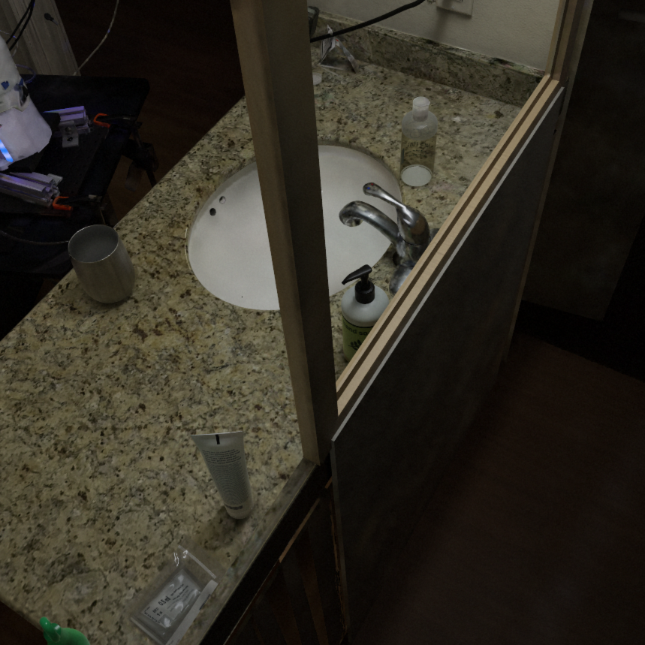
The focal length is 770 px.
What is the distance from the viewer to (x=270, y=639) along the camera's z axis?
109.1cm

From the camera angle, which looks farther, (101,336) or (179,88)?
(179,88)

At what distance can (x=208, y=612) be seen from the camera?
2.796 ft

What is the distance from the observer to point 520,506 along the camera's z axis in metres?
1.860

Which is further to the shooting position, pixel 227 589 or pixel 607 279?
pixel 607 279

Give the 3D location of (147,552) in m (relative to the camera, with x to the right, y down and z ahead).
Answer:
(-0.224, 0.293, 0.979)

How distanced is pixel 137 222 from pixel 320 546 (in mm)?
631

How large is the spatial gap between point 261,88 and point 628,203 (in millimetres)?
1510

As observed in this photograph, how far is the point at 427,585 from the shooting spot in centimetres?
175.8

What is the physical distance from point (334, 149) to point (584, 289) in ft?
3.114

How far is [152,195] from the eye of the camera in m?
1.378

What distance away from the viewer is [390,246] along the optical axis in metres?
1.273

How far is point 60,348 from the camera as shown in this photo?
118.3cm

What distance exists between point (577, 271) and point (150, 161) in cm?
113.1

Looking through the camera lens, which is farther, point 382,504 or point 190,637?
point 382,504

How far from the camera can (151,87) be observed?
9.683ft

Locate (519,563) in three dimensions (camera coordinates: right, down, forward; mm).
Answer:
(452, 555, 1778)

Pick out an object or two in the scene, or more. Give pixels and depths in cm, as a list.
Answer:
- tap handle (408, 218): 116.7 cm
- clear bottle (417, 138): 126.5 cm
- clear flat plastic packet (151, 612): 92.7 cm
- silver metal cup (104, 261): 114.5 cm
